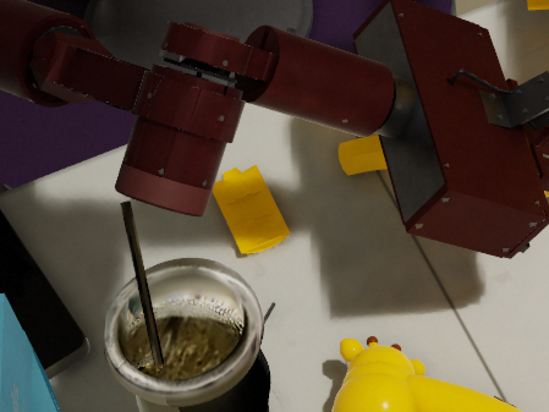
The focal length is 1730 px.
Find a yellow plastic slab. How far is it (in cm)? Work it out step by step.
Pixel: (252, 192)
Edge pixels: (226, 220), (272, 196)
Apparent span = sqrt((272 - 226)^2 + (220 - 196)^2) = 52 px
Physical span ≈ 3.6 cm
Depth = focal length * physical span / apparent span = 1730 * 3.6 / 52 = 119.8 cm
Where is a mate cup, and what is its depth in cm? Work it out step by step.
Pixel: (190, 346)
Edge pixels: (110, 306), (261, 306)
Apparent span = 261 - 110 = 151 px
Physical span ≈ 9.1 cm
Depth = focal length * physical span / apparent span = 1730 * 9.1 / 151 = 104.3 cm
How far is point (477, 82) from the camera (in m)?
1.092
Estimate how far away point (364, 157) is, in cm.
119.9
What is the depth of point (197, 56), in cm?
95.9
